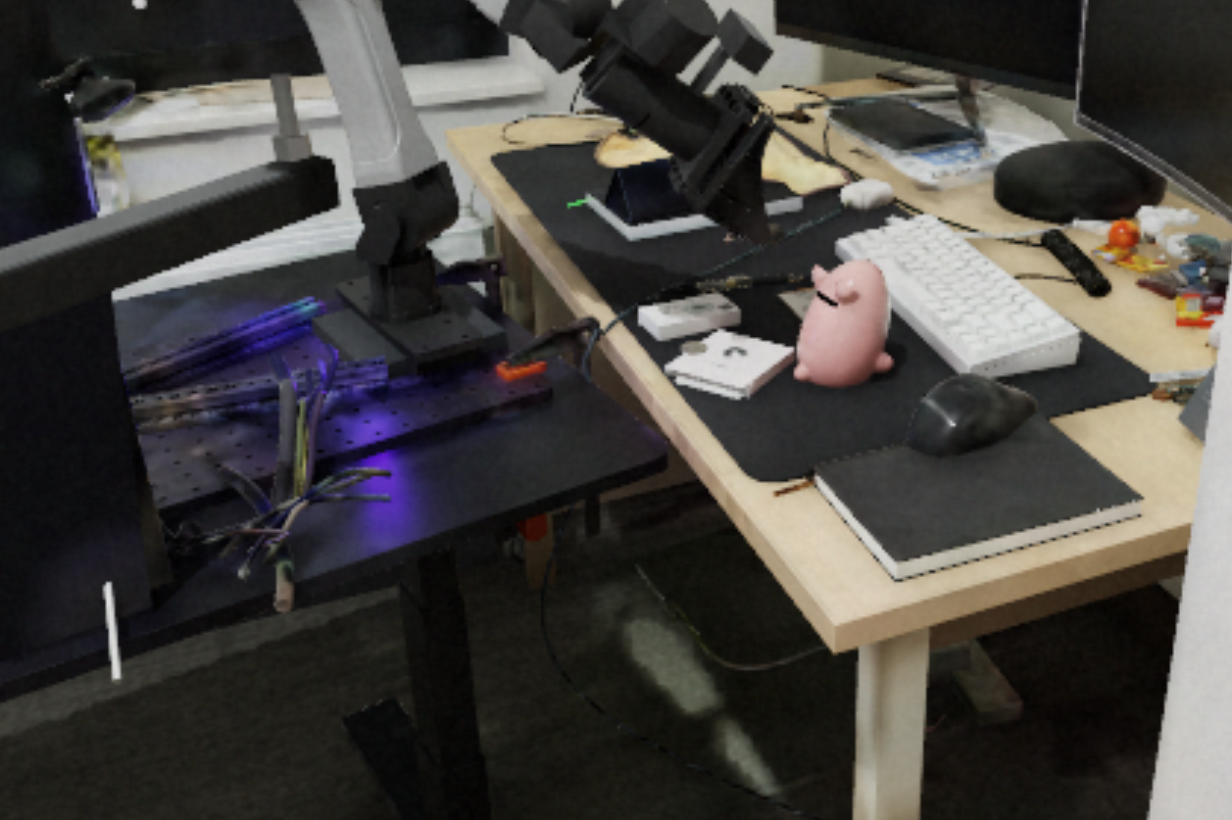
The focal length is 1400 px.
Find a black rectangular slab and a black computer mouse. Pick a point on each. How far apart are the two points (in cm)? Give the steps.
Black rectangular slab: pixel (915, 127), depth ≈ 179.6 cm
Black computer mouse: pixel (980, 412), depth ≈ 111.8 cm
Gap in the image plane ≈ 32.7 cm
Depth gap = 179.6 − 111.8 = 67.8 cm
Distance = √(gap in the image plane² + depth gap²) = √(32.7² + 67.8²) = 75.3 cm
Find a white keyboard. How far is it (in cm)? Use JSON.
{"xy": [951, 304], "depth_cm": 133.7}
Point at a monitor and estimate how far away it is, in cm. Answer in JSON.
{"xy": [983, 1], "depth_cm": 172.8}
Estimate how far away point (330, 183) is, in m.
0.602
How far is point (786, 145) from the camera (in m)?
1.833
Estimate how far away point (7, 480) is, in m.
0.907
